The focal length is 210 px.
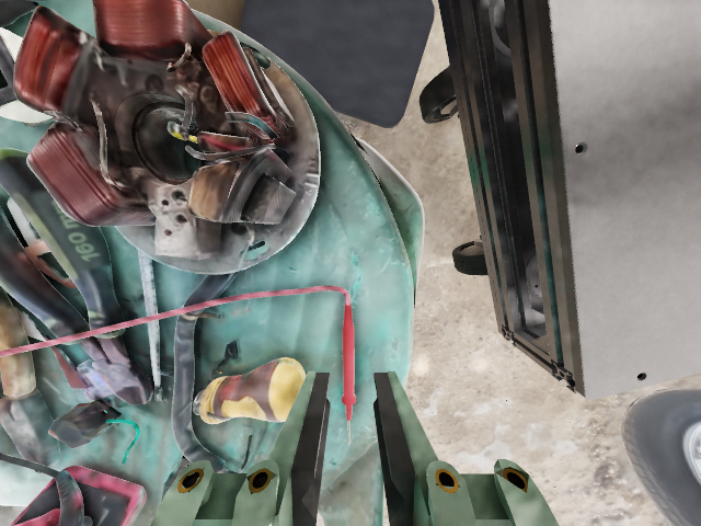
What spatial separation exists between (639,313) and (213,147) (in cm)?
37.5

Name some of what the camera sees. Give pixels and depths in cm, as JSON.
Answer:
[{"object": "small black component", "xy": [89, 427], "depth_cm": 14.3}, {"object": "red probe", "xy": [347, 351], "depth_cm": 13.5}, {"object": "stator plate", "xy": [126, 96], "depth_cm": 8.1}]

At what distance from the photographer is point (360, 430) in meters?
0.159

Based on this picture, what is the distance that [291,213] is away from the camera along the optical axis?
0.110 m

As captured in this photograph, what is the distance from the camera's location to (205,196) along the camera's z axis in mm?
80

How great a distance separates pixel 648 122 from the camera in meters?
0.170

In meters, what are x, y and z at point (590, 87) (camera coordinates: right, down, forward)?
(0.192, -0.140, 0.165)

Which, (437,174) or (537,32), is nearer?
(537,32)

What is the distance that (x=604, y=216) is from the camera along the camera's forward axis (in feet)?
0.612

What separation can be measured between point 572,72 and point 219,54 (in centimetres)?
25.0

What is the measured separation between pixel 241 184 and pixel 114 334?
5.54 inches

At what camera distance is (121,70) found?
79 mm

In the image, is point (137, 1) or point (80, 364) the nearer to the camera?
point (137, 1)

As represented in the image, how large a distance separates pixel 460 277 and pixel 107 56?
0.670 m

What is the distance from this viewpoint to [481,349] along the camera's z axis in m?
0.634

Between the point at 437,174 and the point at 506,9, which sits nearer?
the point at 506,9

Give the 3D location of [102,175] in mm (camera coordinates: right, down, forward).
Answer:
(-96, -34, 80)

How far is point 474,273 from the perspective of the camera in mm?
446
